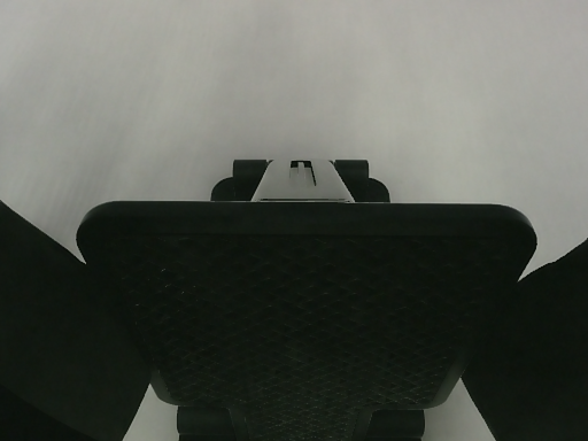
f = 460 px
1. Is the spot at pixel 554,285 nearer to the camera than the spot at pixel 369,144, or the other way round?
the spot at pixel 554,285
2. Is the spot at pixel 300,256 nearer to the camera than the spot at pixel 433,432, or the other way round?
the spot at pixel 300,256
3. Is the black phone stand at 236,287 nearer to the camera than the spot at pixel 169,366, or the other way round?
the black phone stand at 236,287
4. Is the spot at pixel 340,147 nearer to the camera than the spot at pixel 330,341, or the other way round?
the spot at pixel 330,341
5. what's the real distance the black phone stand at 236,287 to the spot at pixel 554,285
1.9 inches
